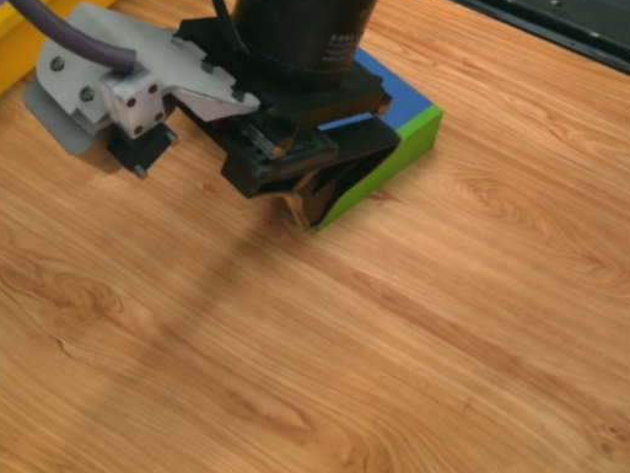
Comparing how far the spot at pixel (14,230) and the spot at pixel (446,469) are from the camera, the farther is the spot at pixel (14,230).
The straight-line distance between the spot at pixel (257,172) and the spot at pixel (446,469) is 194 mm.
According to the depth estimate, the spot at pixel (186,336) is 408 mm from the camera.
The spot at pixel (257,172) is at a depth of 284 mm.
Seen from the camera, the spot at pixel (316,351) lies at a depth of 407 mm.
